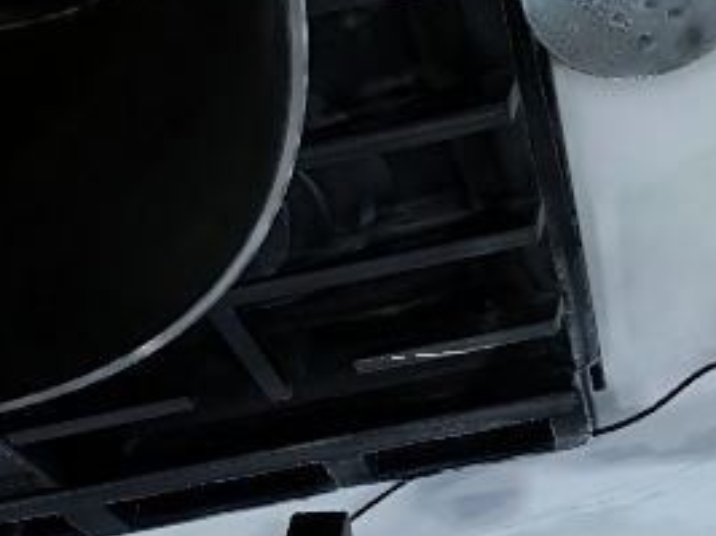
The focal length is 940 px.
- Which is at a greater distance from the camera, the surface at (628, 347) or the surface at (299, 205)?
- The surface at (628, 347).
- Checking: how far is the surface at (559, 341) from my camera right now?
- About 42.9 cm.
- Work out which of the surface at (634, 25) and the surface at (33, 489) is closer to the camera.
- The surface at (634, 25).
